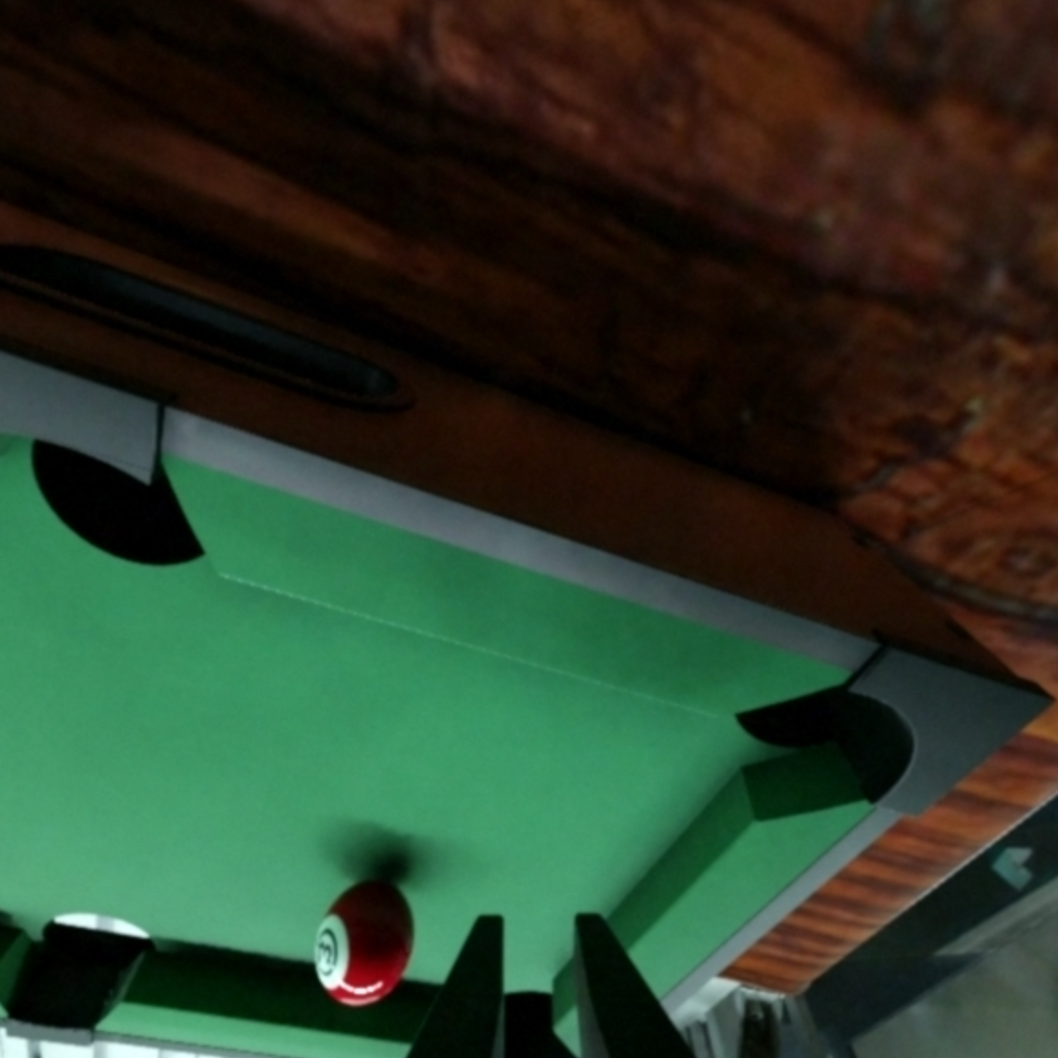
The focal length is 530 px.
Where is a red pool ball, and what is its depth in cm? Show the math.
Location: (365, 961)
Endpoints: (317, 942), (414, 942)
Span in pixels = 414 − 317 = 97 px
Physical span ≈ 2.5 cm
Distance = focal length × physical span / span in pixels = 530 × 2.5 / 97 = 13.7 cm
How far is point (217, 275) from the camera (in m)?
0.13
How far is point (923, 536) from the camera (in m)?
0.17
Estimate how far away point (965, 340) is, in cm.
14.1
